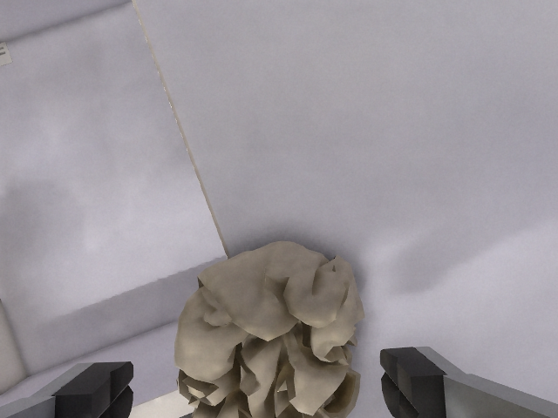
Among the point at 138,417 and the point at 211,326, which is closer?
the point at 211,326

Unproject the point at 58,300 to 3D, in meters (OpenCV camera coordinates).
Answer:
(-0.244, 0.101, 0.263)

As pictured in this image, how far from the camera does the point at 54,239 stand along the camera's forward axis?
26.4 centimetres

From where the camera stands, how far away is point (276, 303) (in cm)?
7.6

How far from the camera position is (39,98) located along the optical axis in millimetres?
268

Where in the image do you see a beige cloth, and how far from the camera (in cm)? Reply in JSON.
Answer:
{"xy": [261, 356], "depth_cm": 7.4}

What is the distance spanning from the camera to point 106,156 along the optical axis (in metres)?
0.27

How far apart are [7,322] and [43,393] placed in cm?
32.3

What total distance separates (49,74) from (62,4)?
73mm

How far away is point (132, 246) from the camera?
0.877 feet

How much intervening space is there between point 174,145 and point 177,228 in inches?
3.72

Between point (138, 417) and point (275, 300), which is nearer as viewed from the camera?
point (275, 300)

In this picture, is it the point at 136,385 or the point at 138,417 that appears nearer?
the point at 138,417

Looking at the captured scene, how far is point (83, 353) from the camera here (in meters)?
0.26

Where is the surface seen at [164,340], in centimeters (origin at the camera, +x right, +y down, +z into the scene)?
(-10.6, 12.2, 22.0)

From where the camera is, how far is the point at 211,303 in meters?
0.07

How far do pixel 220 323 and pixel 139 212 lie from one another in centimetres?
24.3

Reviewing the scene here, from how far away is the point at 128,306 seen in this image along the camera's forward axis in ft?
0.87
